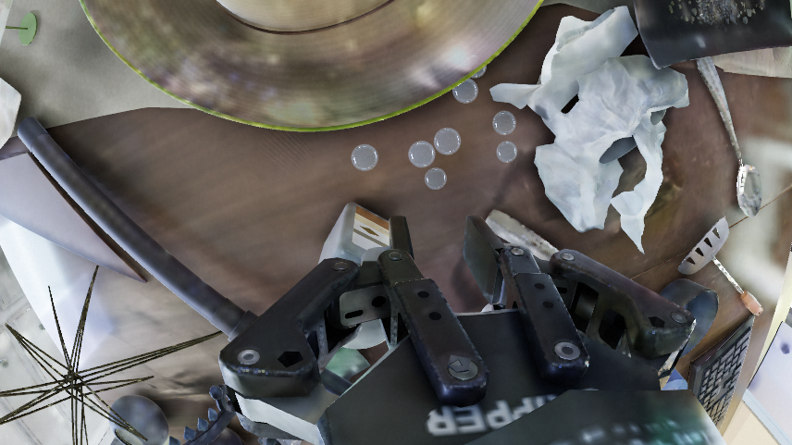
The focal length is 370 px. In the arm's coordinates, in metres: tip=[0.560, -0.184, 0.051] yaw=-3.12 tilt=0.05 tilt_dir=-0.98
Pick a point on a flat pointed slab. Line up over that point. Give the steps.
Flat pointed slab: at (18, 178)
Going straight down, the gripper lands at: (414, 183)
Gap right in the picture ≈ -0.395 m
Gap up in the picture ≈ 0.017 m
Picture right, in the arm's axes = (cos(yaw), sin(yaw)) = (cos(-3.12), sin(-3.12)) = (-1.000, -0.022)
Picture up, in the arm's axes = (-sin(yaw), cos(yaw)) = (0.022, -1.000)
Move = gap right × picture right + gap up × picture up = -0.395 × (-1.000, -0.022) + 0.017 × (0.022, -1.000) = (0.395, -0.008) m
Goal = tip + move = (0.560, -0.184) + (0.395, -0.008) = (0.955, -0.192) m
Distance to move = √(0.395² + (-0.008)²) = 0.395 m
Lined up already (within 0.02 m)? 0.395 ≥ 0.02, so no
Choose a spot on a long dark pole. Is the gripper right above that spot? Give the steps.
Long dark pole: at (36, 138)
Going straight down, the gripper lands at: (414, 183)
Gap right in the picture ≈ -0.328 m
Gap up in the picture ≈ 0.054 m
Picture right, in the arm's axes = (cos(yaw), sin(yaw)) = (cos(-3.12), sin(-3.12)) = (-1.000, -0.022)
Picture up, in the arm's axes = (-sin(yaw), cos(yaw)) = (0.022, -1.000)
Move = gap right × picture right + gap up × picture up = -0.328 × (-1.000, -0.022) + 0.054 × (0.022, -1.000) = (0.329, -0.047) m
Goal = tip + move = (0.560, -0.184) + (0.329, -0.047) = (0.889, -0.231) m
Distance to move = √(0.329² + (-0.047)²) = 0.332 m
Lined up (within 0.02 m)? 0.332 ≥ 0.02, so no
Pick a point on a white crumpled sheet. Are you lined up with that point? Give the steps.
White crumpled sheet: at (637, 83)
Going straight down, the gripper lands at: (414, 183)
Gap right in the picture ≈ 0.161 m
Gap up in the picture ≈ 0.085 m
Picture right, in the arm's axes = (cos(yaw), sin(yaw)) = (cos(-3.12), sin(-3.12)) = (-1.000, -0.022)
Picture up, in the arm's axes = (-sin(yaw), cos(yaw)) = (0.022, -1.000)
Move = gap right × picture right + gap up × picture up = 0.161 × (-1.000, -0.022) + 0.085 × (0.022, -1.000) = (-0.159, -0.089) m
Goal = tip + move = (0.560, -0.184) + (-0.159, -0.089) = (0.401, -0.273) m
Distance to move = √((-0.159)² + (-0.089)²) = 0.182 m
Lined up (within 0.02 m)? 0.182 ≥ 0.02, so no
